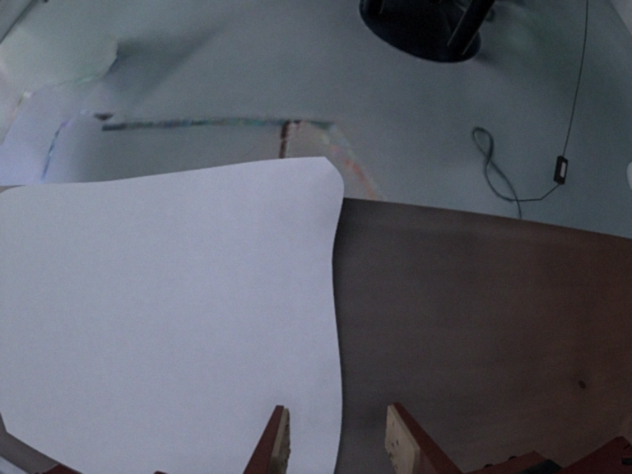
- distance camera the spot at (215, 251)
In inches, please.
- Looks like 5.7 inches.
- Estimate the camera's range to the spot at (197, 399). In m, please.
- I'd estimate 0.134 metres.
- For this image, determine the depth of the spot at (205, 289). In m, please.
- Roughly 0.142 metres from the viewpoint.
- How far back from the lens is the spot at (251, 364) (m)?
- Roughly 0.137 metres.
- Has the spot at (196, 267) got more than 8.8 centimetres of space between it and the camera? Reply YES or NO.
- YES
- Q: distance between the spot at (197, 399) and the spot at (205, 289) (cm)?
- I'd say 6.2 centimetres.
